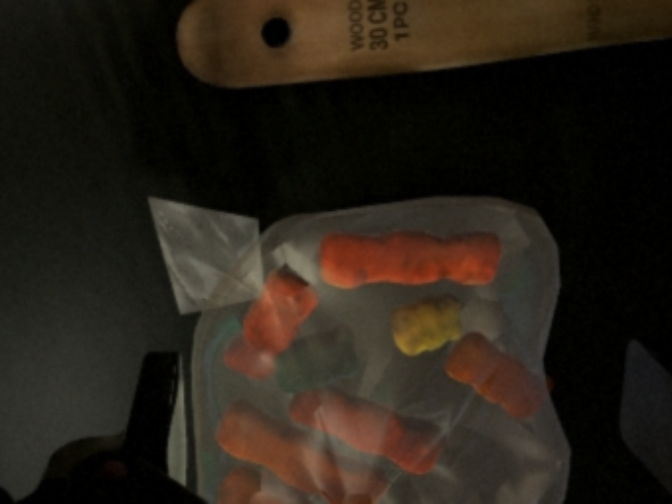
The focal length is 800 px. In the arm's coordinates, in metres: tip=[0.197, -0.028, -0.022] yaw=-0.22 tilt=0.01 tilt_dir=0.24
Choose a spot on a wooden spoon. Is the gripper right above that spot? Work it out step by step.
Wooden spoon: pixel (631, 0)
Going straight down, the gripper lands at: (366, 317)
Offset right in the picture: about 0.054 m
Offset up in the picture: about 0.073 m
Picture right, in the arm's axes = (cos(yaw), sin(yaw)) = (cos(-0.22), sin(-0.22)) = (0.976, -0.218)
Picture up, in the arm's axes = (-sin(yaw), cos(yaw)) = (0.218, 0.976)
Move = offset right * picture right + offset up * picture up = 0.054 * (0.976, -0.218) + 0.073 * (0.218, 0.976) = (0.069, 0.059) m
Target = tip + move = (0.197, -0.028) + (0.069, 0.059) = (0.266, 0.031) m
Distance to move = sqrt(0.069^2 + 0.059^2) = 0.091 m
Lined up (within 0.02 m)? 0.091 >= 0.02, so no
